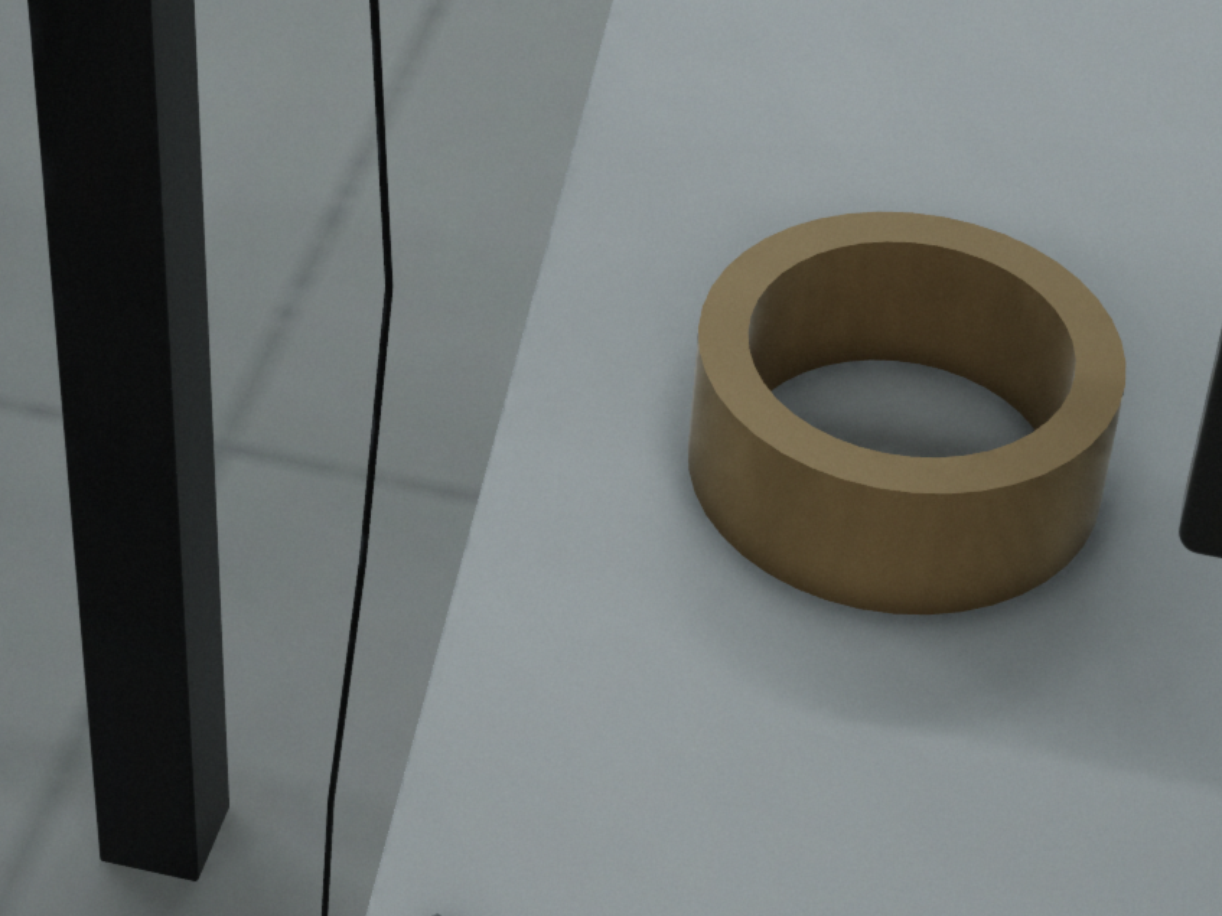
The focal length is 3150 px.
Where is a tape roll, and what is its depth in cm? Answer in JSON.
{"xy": [789, 489], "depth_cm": 66.6}
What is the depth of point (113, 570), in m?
1.387
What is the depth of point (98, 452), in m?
1.343
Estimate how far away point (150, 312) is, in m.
1.285
